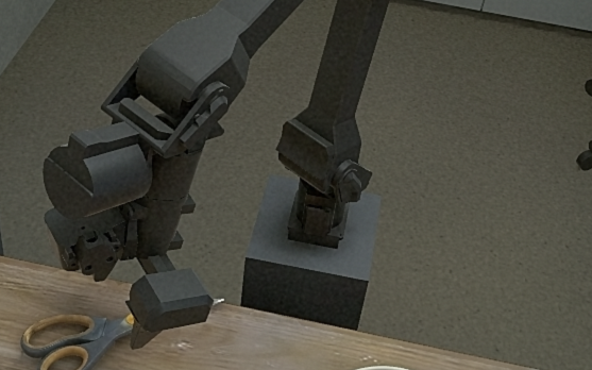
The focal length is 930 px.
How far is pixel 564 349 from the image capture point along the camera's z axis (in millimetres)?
2103

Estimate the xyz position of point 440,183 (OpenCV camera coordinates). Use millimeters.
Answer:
(384, -4, 2463)

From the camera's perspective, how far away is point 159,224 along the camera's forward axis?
31.38 inches

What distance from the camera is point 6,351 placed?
93.0 centimetres

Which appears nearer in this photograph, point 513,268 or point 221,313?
point 221,313

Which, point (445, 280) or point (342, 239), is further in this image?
point (445, 280)

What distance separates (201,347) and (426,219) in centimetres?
147.0

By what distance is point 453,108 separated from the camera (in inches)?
106.41

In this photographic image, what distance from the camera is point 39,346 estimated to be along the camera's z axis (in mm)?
938

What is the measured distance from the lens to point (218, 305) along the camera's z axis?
3.263ft

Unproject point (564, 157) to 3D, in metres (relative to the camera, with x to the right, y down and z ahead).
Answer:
(0.758, -0.076, 2.593)

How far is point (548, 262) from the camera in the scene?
2.294m

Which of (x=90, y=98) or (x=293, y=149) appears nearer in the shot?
(x=293, y=149)

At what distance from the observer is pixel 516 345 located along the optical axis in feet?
6.885

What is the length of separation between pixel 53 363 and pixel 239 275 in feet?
4.087

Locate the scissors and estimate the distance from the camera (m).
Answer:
[99, 335], 0.937 m

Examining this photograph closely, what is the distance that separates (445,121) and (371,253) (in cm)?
164.1

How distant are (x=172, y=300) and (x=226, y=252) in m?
1.444
